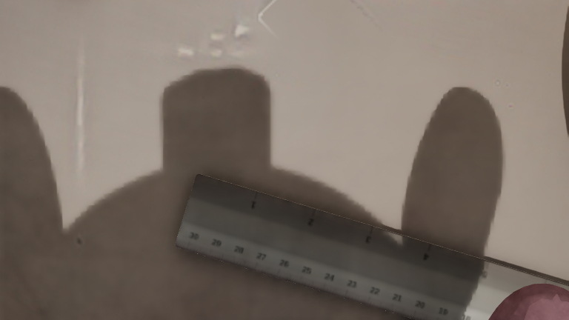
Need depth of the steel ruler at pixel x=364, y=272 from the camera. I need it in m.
0.276 metres
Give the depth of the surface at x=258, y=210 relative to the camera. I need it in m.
0.276 metres
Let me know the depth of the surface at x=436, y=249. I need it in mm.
275 millimetres
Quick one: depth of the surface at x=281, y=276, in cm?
27.7 centimetres
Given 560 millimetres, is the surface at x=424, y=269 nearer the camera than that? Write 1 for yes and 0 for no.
1
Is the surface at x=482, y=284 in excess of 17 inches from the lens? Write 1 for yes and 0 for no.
0
